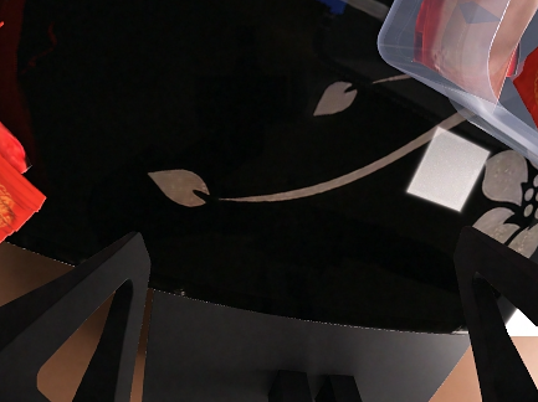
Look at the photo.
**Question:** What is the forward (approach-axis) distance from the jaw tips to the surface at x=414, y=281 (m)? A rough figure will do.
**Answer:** 0.14 metres

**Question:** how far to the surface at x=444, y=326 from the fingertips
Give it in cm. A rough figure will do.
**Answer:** 32 centimetres

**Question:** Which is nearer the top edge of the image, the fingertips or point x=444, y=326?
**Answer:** the fingertips

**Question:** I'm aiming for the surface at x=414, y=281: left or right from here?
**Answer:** right

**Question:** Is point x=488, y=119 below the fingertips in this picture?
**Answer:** no

